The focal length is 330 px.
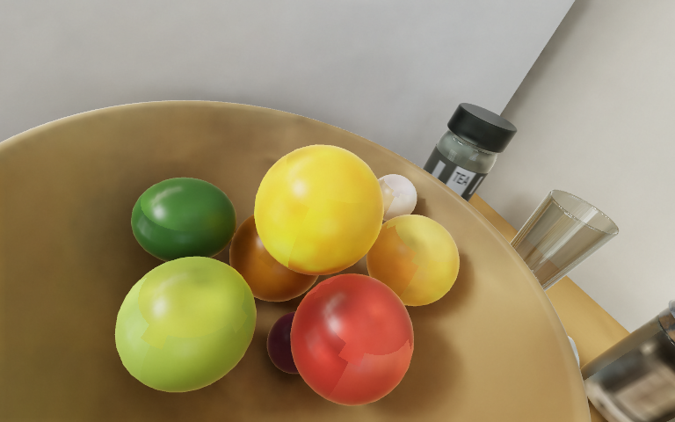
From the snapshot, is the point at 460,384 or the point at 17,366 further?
the point at 460,384

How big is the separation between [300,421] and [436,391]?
0.289 feet

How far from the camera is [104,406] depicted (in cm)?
15.6

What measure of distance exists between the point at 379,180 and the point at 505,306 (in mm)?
133

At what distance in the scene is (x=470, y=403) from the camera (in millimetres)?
193

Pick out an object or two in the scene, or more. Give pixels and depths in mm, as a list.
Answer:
- jar (484, 130): 320 mm
- yellow fruit (323, 216): 163 mm
- red fruit (371, 343): 151 mm
- dark green fruit (168, 229): 187 mm
- clear glass (564, 240): 335 mm

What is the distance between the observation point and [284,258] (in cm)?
18.0

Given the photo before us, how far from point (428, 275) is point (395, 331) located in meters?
0.067

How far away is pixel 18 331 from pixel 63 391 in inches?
1.30

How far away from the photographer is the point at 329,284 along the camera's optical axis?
17.4 cm

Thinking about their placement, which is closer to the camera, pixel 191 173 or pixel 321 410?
pixel 321 410

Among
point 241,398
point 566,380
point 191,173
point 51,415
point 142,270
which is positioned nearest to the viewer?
point 51,415

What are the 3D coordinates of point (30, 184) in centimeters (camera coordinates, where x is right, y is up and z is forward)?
(-16.0, 1.4, 17.1)

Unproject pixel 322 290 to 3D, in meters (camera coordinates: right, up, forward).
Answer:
(-0.008, -0.042, 0.171)

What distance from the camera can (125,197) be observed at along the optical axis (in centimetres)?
22.7

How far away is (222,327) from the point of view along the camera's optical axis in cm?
13.9

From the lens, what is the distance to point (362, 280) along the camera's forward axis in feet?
0.574

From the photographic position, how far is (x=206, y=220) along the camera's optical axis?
196mm
